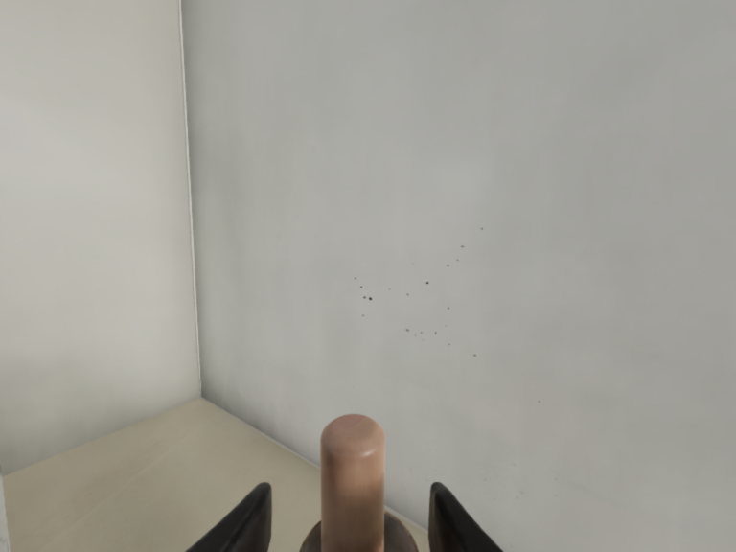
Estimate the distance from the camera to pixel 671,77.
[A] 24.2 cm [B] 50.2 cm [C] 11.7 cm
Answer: [A]
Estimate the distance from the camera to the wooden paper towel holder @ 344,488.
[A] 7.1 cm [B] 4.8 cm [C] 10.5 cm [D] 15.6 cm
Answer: [C]
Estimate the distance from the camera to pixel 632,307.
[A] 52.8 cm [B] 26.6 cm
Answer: [B]
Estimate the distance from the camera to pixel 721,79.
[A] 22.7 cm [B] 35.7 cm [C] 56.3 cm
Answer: [A]
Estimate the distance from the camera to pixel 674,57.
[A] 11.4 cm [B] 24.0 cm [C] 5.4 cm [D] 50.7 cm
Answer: [B]
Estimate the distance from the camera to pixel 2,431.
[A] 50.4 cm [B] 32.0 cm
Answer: [A]
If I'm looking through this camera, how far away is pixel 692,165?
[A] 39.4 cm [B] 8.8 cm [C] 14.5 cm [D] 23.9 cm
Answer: [D]
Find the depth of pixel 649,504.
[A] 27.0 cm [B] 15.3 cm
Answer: [A]
